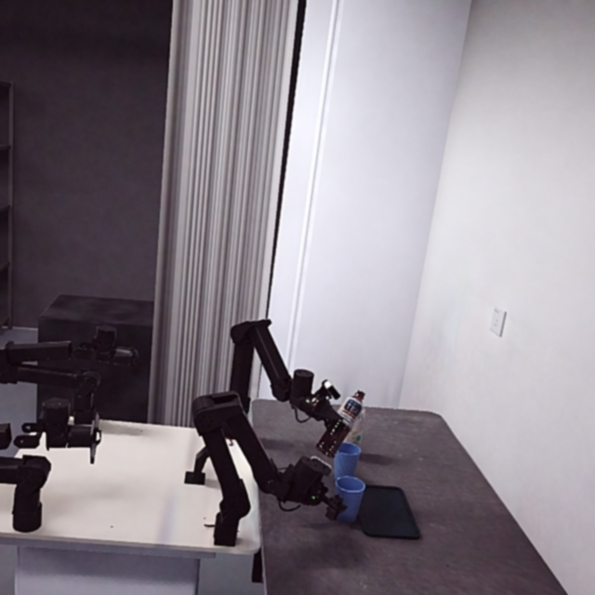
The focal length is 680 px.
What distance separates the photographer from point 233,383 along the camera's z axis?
7.363 feet

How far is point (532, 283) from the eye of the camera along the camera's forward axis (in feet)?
6.768

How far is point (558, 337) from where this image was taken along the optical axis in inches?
73.75

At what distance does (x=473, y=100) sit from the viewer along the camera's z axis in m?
2.743

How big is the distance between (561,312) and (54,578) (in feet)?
5.140

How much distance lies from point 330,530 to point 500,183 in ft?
4.346

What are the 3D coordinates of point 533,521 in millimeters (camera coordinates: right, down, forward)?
(664, 630, 1905)

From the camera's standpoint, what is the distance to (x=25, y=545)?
1697 millimetres

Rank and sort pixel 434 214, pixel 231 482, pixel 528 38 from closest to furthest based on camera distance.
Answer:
pixel 231 482
pixel 528 38
pixel 434 214

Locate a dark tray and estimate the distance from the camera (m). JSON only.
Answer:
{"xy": [388, 503], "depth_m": 2.010}

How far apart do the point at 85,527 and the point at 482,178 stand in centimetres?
182.3

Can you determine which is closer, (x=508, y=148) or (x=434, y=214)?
(x=508, y=148)

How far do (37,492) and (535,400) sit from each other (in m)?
1.374

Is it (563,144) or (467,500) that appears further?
(467,500)

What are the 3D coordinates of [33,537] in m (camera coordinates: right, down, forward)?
(-0.646, 0.589, 1.656)

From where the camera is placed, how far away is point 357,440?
2.255 m

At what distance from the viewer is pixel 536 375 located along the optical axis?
77.66 inches

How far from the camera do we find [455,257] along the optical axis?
2768 mm
